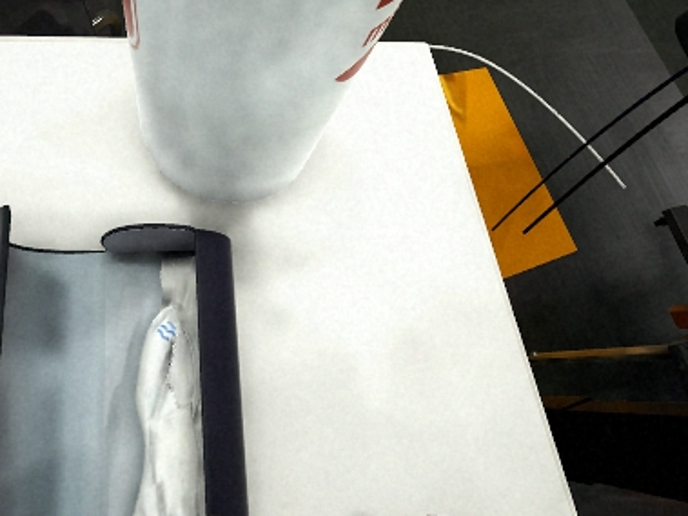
Prompt: quick check: the glasses case at (69,480) or the surface at (629,64) closer to cam?
Response: the glasses case at (69,480)

Prompt: quick check: the surface at (113,402) or the surface at (325,80) closer to cam?
Response: the surface at (325,80)

Prompt: quick check: the surface at (187,362) or the surface at (549,446) closer to cam?
Response: the surface at (187,362)

Prompt: quick check: the surface at (215,367) or the surface at (549,322) closer to cam?
Response: the surface at (215,367)

